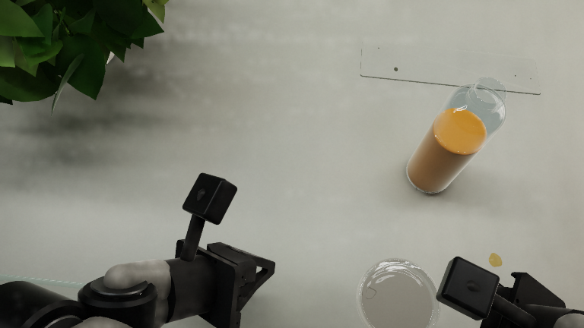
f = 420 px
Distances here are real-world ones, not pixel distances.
- what is distance between the spot at (468, 195) and the spot at (182, 42)
- ~52.7 centimeters
- what is distance between the spot at (154, 118) and the spot at (119, 189)
- ~12.6 centimeters
- what is distance between the spot at (212, 9) and the spot at (86, 29)
- ~33.8 centimeters
- So is the spot at (154, 118) further from the camera than 100 centimeters, would you say?
- no
- So how far away from us is the spot at (468, 195) in this picture?
- ~61.4 centimeters
- Work out how far the spot at (182, 42) is from the camera's viewpoint.
- ~72.8 centimeters
